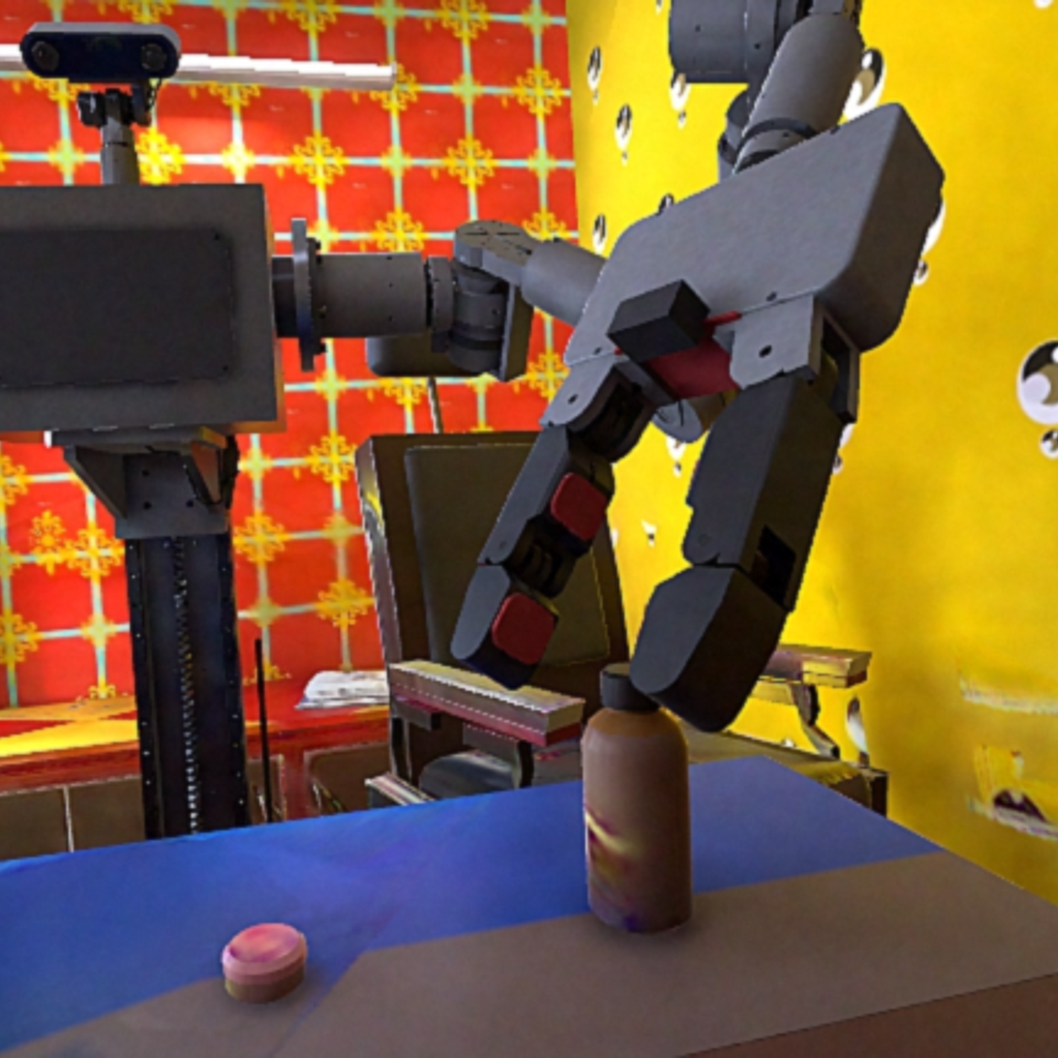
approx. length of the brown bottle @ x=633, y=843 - 10.1 cm
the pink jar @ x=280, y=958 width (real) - 3.5 cm
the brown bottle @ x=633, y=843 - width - 4.8 cm
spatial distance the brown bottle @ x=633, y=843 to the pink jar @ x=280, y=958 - 16.3 cm
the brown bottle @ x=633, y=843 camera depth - 36.3 cm
